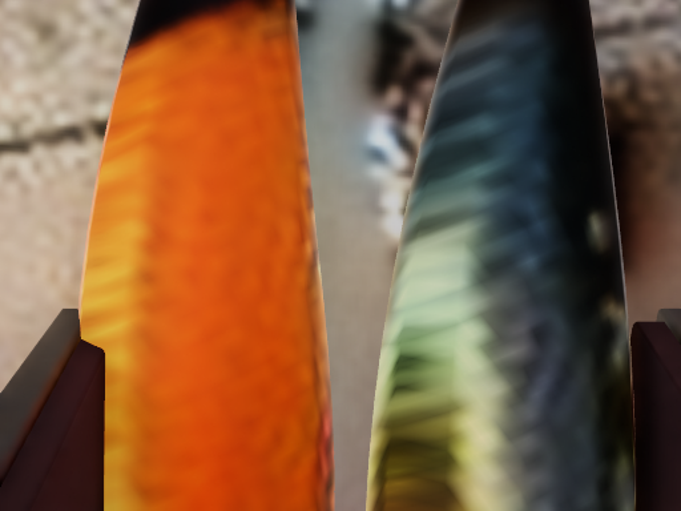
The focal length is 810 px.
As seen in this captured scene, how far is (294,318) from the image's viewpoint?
0.08m

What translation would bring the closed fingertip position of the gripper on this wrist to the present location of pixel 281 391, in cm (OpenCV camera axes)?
(-1.0, -0.4, -1.1)

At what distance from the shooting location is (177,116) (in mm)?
79

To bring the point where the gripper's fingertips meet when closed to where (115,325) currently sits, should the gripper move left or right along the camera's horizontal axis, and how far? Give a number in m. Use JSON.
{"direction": "left", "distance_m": 0.026}

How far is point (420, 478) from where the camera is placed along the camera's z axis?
7.8cm

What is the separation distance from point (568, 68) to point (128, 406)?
54 millimetres

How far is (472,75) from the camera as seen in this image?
0.261 ft

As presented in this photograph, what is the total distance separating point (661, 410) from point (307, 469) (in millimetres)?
35

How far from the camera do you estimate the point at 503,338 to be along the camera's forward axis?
0.252ft

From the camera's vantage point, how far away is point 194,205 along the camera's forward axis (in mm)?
78

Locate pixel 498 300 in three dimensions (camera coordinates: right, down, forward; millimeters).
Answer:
(15, 4, 77)

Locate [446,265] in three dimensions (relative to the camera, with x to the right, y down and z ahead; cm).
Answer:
(1.0, 0.1, 7.9)

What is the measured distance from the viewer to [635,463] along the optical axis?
83 millimetres

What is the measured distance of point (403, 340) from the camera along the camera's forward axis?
80 millimetres

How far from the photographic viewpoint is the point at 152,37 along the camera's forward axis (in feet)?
0.26

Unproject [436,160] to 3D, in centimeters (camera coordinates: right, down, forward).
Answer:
(1.0, -0.9, 8.0)

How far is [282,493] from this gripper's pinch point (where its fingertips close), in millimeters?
16
